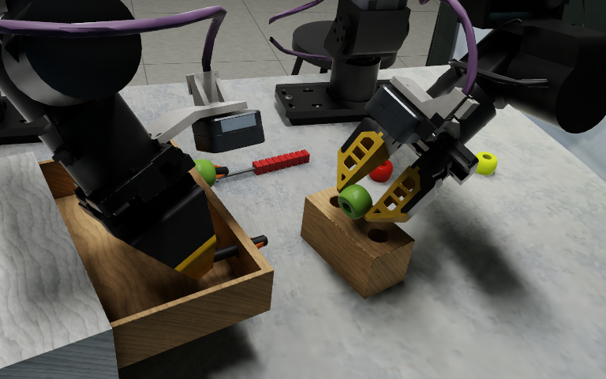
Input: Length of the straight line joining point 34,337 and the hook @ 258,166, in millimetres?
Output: 356 millimeters
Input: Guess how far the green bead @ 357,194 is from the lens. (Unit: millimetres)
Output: 503 millimeters
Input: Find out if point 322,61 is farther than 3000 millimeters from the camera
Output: no
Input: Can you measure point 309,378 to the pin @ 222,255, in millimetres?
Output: 119 millimeters
